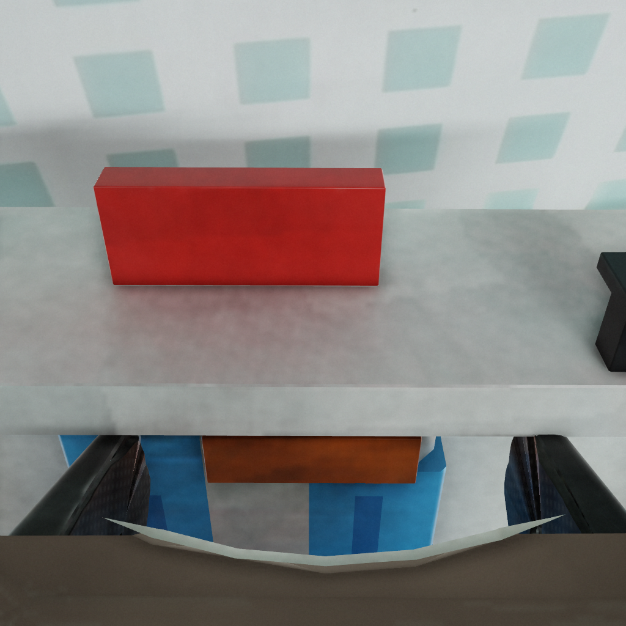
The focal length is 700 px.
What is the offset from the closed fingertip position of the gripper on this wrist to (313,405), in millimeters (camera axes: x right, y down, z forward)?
(-1, -11, -14)

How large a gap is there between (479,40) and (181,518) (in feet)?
0.723

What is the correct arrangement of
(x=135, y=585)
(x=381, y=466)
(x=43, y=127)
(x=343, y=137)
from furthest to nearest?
(x=343, y=137), (x=43, y=127), (x=381, y=466), (x=135, y=585)

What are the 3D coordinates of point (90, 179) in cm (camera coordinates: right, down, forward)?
(-10.1, -6.0, 31.5)

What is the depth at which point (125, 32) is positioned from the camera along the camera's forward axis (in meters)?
0.256

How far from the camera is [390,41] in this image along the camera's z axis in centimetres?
27.5

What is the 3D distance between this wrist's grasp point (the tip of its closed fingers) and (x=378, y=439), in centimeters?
1.3

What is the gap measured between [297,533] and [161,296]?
73mm

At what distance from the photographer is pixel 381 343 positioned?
104 millimetres

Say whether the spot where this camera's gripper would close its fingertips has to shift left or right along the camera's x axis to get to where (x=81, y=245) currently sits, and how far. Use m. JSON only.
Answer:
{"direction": "left", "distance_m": 0.042}

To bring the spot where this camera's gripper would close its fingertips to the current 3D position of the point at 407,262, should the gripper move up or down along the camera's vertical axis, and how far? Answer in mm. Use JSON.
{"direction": "up", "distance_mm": 32}

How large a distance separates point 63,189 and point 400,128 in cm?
15.5

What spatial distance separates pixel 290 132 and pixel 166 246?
0.686 ft

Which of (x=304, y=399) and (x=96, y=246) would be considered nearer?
(x=304, y=399)

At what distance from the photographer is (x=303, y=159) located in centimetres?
32.3

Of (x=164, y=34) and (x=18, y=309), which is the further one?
(x=164, y=34)

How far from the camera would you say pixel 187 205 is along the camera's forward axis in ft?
0.349

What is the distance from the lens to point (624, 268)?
9.8 centimetres

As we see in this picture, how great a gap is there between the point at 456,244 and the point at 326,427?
4.5 cm

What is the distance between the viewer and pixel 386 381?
97mm

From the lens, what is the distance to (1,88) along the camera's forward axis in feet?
0.884

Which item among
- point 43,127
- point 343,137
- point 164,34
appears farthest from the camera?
point 343,137

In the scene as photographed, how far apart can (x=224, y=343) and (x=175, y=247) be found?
0.062 feet

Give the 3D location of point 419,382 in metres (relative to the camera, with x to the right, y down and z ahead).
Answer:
(0.015, 0.010, 0.097)

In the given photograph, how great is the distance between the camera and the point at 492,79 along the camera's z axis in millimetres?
297

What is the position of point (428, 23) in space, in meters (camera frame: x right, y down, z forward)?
(0.045, -0.112, 0.270)

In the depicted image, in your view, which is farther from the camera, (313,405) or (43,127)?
(43,127)
